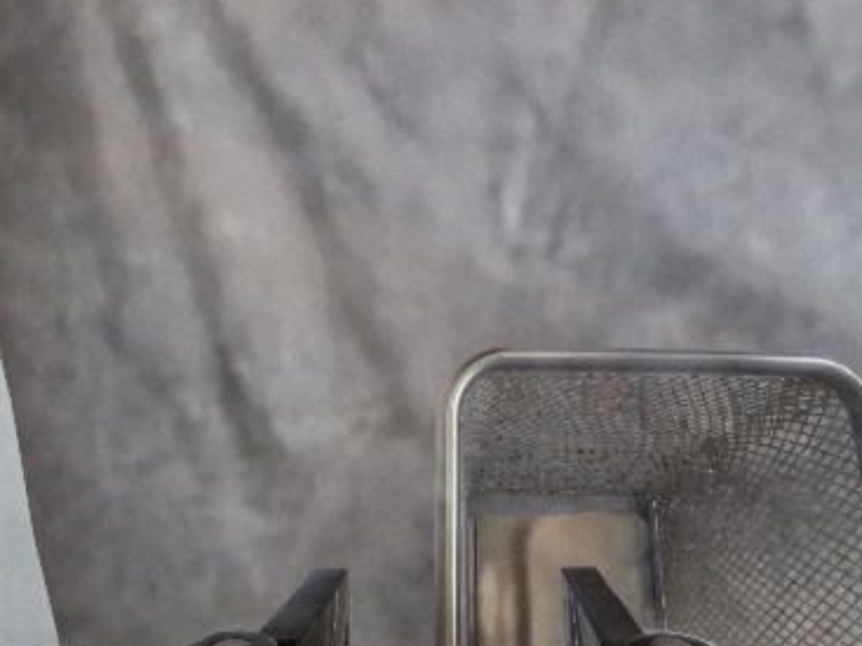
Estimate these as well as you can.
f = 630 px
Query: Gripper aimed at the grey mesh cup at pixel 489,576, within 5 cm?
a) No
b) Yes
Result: b)
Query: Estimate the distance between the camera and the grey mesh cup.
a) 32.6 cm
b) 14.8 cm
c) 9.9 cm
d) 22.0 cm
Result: d)
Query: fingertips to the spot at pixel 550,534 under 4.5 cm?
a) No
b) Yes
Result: a)
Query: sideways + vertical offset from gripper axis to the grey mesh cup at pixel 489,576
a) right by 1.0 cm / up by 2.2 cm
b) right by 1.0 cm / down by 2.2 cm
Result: b)
